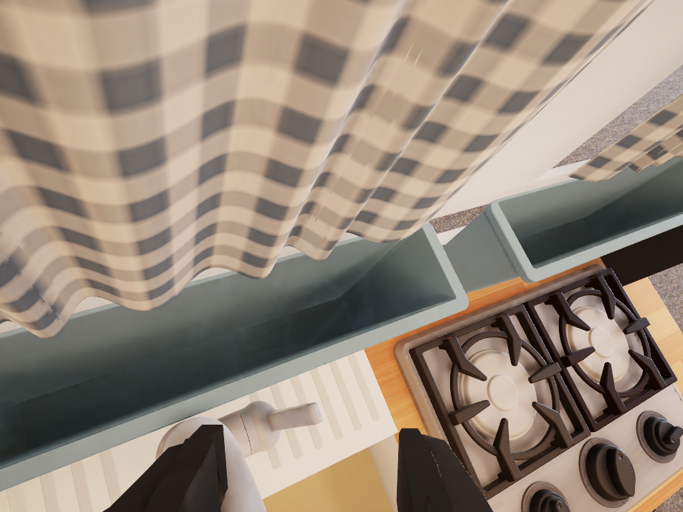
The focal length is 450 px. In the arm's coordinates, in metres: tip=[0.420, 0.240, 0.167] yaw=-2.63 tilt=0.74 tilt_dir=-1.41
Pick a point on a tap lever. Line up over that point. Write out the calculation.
Tap lever: pixel (259, 431)
Where the gripper would land: (237, 459)
Gap right in the picture ≈ 0.012 m
Gap up in the picture ≈ 0.017 m
Picture right, in the arm's axes = (cos(yaw), sin(yaw)) = (cos(-2.63), sin(-2.63)) = (-0.872, -0.490)
Picture up, in the arm's axes = (-sin(yaw), cos(yaw)) = (0.490, -0.872)
Move = gap right × picture right + gap up × picture up = 0.012 × (-0.872, -0.490) + 0.017 × (0.490, -0.872) = (-0.002, -0.021) m
Goal = tip + move = (0.420, 0.240) + (-0.002, -0.021) = (0.418, 0.219) m
Length of the move = √((-0.002)² + (-0.021)²) = 0.021 m
Already lined up (within 0.02 m)? 0.021 ≥ 0.02, so no
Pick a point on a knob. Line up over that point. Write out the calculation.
Knob: pixel (601, 467)
Where the gripper would land: (237, 459)
Gap right in the picture ≈ 0.323 m
Gap up in the picture ≈ -0.006 m
Picture right, in the arm's axes = (cos(yaw), sin(yaw)) = (cos(-2.63), sin(-2.63)) = (-0.872, -0.490)
Picture up, in the arm's axes = (-sin(yaw), cos(yaw)) = (0.490, -0.872)
Move = gap right × picture right + gap up × picture up = 0.323 × (-0.872, -0.490) + (-0.006) × (0.490, -0.872) = (-0.285, -0.153) m
Goal = tip + move = (0.420, 0.240) + (-0.285, -0.153) = (0.135, 0.087) m
Length of the move = √((-0.285)² + (-0.153)²) = 0.323 m
Already lined up (within 0.02 m)? 0.323 ≥ 0.02, so no
